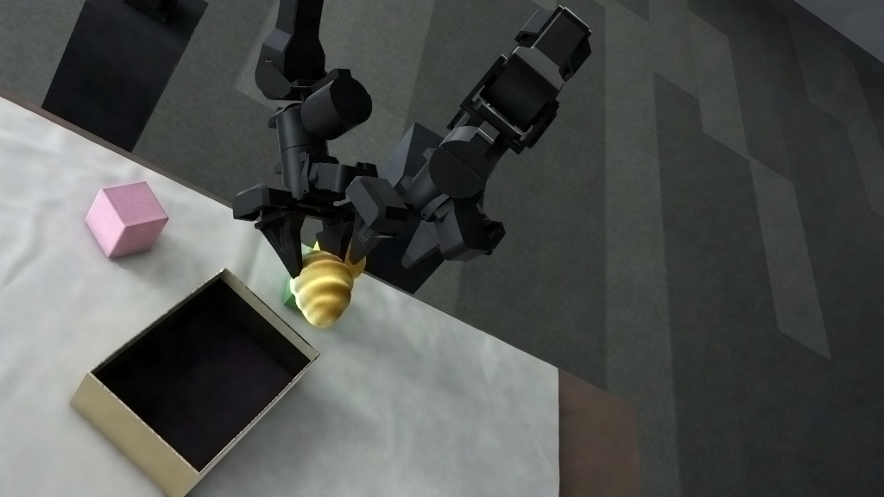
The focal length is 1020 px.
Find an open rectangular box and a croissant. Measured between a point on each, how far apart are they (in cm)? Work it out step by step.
Open rectangular box: pixel (166, 413), depth ≈ 114.2 cm
Croissant: pixel (315, 279), depth ≈ 113.3 cm
Offset in the image plane ≈ 22.5 cm
Depth offset = 114.2 - 113.3 = 0.9 cm
Straight-line distance = √(offset in the image plane² + depth offset²) = √(22.5² + 0.9²) = 22.5 cm
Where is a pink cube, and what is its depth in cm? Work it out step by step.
Pixel: (120, 233)
Edge pixels: (107, 187), (145, 249)
Size in pixels = √((145 - 107)² + (249 - 187)²) = 73 px
Actual size ≈ 9.2 cm
Depth = focal length · actual size / size in pixels = 1020 · 9.2 / 73 = 128.5 cm
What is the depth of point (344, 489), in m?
1.213
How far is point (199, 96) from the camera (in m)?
2.653
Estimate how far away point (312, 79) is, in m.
1.210
